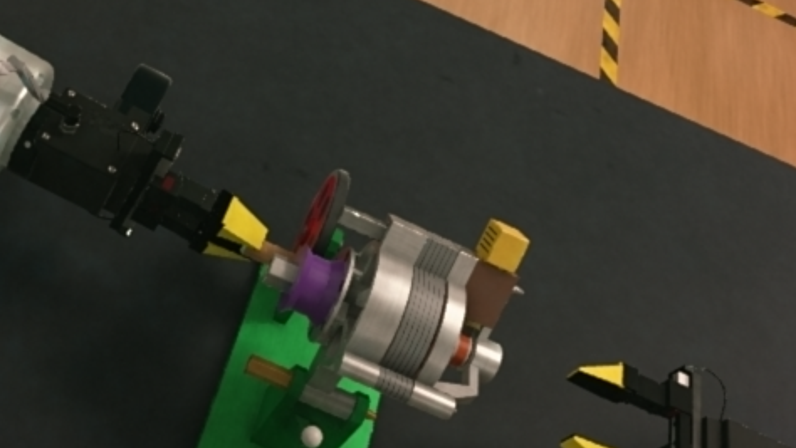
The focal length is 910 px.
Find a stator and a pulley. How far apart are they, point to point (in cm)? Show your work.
Stator: at (403, 349), depth: about 60.6 cm
Pulley: at (313, 289), depth: about 62.4 cm
Difference across the image: about 7.0 cm
Depth difference = 62.4 - 60.6 = 1.8 cm
Total distance = sqrt(difference across the image^2 + depth difference^2) = sqrt(7.0^2 + 1.8^2) = 7.2 cm
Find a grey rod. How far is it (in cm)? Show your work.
Pixel: (365, 222)
Opposite edges: (338, 213), (384, 233)
Size in pixels = sqrt((384 - 338)^2 + (233 - 213)^2) = 50 px
Actual size: about 3.5 cm
Depth = focal length * actual size / size in pixels = 910 * 3.5 / 50 = 63.7 cm
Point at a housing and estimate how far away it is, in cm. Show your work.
Pixel: (469, 279)
Opposite edges: (441, 417), (489, 263)
Size in pixels = sqrt((489 - 441)^2 + (417 - 263)^2) = 161 px
Actual size: about 10.9 cm
Depth = focal length * actual size / size in pixels = 910 * 10.9 / 161 = 61.6 cm
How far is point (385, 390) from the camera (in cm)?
60.2
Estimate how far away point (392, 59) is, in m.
1.027
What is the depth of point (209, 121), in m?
0.898
